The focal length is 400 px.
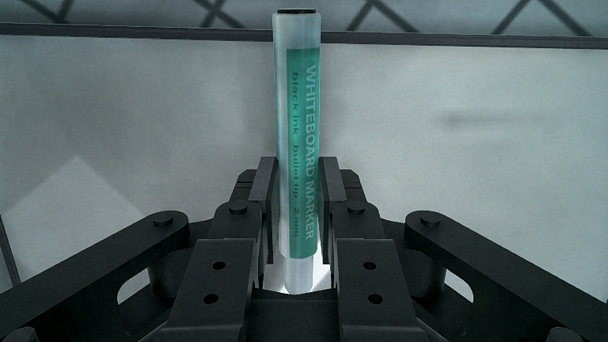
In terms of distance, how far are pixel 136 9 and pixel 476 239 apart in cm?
14.4

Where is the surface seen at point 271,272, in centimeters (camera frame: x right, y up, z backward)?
(-1.5, -4.9, -19.0)

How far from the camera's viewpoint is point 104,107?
0.16m

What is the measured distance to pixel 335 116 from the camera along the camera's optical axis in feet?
0.53

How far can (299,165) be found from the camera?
135 millimetres

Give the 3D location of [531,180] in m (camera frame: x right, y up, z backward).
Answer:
(0.099, -0.004, -0.171)

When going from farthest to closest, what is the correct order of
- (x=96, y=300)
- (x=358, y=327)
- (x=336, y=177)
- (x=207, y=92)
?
(x=207, y=92) → (x=336, y=177) → (x=96, y=300) → (x=358, y=327)

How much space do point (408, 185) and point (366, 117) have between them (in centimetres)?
3.7

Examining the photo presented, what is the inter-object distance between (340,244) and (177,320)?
0.114 feet

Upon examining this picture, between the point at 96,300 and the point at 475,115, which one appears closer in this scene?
the point at 96,300

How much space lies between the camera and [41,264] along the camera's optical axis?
0.19 m

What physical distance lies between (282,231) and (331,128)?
0.154 feet

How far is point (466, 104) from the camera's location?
159 mm

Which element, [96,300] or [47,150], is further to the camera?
[47,150]

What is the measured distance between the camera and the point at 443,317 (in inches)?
3.78

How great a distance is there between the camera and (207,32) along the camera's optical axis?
147mm

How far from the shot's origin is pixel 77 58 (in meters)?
0.15

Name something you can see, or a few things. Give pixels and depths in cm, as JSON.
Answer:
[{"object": "marker", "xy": [293, 81], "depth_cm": 12.3}]
